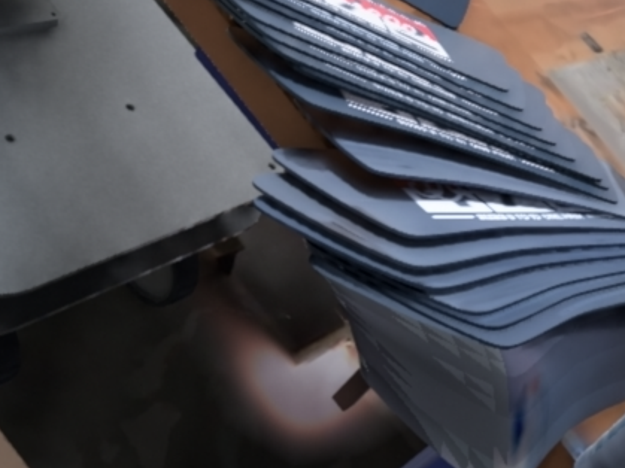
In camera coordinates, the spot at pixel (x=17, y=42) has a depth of 120 cm.
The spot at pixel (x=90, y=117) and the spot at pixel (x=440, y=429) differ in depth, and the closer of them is the spot at pixel (x=440, y=429).
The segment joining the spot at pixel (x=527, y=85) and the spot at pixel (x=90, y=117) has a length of 76 cm.
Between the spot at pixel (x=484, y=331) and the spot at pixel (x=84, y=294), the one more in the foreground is the spot at pixel (x=484, y=331).
